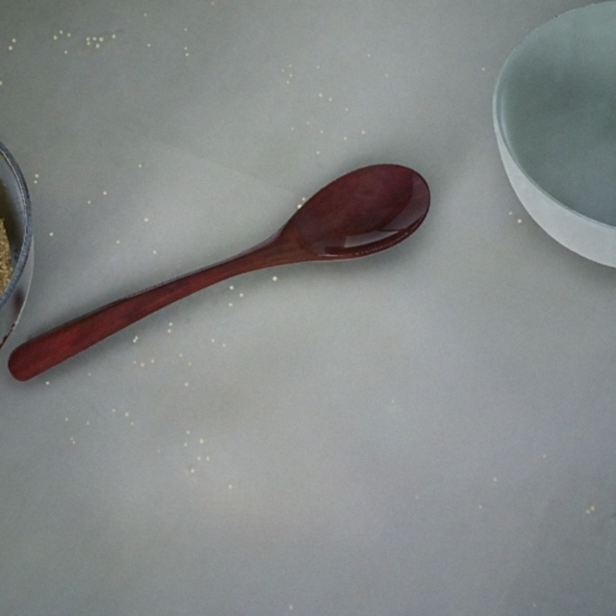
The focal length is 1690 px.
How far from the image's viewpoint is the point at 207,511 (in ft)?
2.027

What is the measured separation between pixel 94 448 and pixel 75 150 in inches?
5.72

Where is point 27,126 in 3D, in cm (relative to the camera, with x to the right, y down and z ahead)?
(-12.0, -7.7, 72.2)

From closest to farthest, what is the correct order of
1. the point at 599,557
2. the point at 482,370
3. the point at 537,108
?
the point at 599,557, the point at 482,370, the point at 537,108

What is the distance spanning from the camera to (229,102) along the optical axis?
72.9 centimetres

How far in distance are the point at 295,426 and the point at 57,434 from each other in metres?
0.090

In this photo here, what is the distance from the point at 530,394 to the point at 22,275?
19.7 cm

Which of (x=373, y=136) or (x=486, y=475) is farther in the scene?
(x=373, y=136)

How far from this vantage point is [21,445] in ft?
2.080

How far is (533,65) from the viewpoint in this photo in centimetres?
68.3

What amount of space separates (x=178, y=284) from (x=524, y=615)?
0.184m

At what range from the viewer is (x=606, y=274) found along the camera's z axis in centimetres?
67.7

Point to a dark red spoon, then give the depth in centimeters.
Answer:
[347, 229], 68.5 centimeters

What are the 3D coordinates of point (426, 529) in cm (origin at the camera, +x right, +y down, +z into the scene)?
(4.3, 8.0, 61.3)

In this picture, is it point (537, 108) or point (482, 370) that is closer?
point (482, 370)

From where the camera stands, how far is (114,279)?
677 mm

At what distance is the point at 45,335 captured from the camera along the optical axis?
0.654 metres

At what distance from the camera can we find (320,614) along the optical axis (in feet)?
1.952
